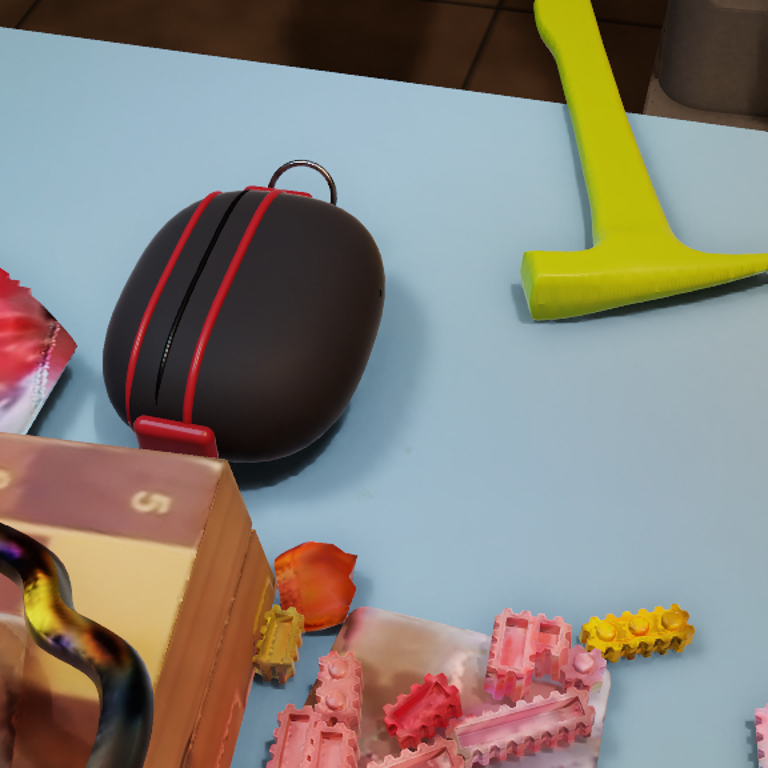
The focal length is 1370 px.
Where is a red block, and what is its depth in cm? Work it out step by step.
Position in the image: (434, 712)
Edge pixels: (389, 735), (456, 686)
Span in the image = √((456 - 389)² + (735 - 686)²) = 83 px
Actual span ≈ 1.7 cm
Distance from the camera = focal length × actual span / span in the image = 1370 × 1.7 / 83 = 28.1 cm
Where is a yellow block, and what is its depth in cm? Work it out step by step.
Position in the image: (608, 636)
Edge pixels: (582, 642), (693, 625)
Span in the image = √((693 - 582)² + (642 - 625)²) = 112 px
Actual span ≈ 2.3 cm
Distance from the camera = focal length × actual span / span in the image = 1370 × 2.3 / 112 = 28.1 cm
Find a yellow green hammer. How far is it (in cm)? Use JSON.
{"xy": [647, 246], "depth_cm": 35.8}
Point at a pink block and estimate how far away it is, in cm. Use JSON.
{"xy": [558, 711], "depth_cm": 28.3}
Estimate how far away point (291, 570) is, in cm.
31.4
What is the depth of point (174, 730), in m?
0.254
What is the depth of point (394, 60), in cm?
166.7
